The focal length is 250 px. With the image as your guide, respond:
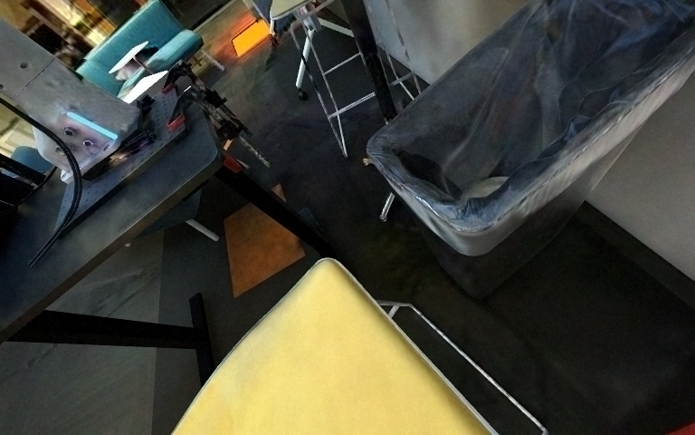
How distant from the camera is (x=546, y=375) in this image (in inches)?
31.21

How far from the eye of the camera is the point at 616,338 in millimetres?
769

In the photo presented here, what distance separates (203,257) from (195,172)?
4.803 ft

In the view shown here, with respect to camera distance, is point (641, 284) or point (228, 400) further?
point (641, 284)

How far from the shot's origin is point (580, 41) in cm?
49.3

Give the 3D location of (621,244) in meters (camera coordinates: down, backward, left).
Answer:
(0.088, -0.837, -0.903)

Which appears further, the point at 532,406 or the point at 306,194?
the point at 306,194

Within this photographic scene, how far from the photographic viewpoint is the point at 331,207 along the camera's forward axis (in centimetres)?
144.0

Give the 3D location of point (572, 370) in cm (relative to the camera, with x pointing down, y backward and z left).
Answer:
(46.6, -77.6, -68.7)

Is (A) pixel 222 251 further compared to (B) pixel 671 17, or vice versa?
(A) pixel 222 251

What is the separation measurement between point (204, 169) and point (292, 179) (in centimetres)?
125.7

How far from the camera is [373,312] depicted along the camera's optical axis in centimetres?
32.1

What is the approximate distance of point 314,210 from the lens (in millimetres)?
1482

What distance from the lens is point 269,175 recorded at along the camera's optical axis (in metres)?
1.801

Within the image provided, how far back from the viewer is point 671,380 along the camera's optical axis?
0.692 metres

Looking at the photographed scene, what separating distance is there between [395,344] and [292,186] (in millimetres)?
1460

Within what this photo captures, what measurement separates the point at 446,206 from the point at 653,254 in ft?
2.826
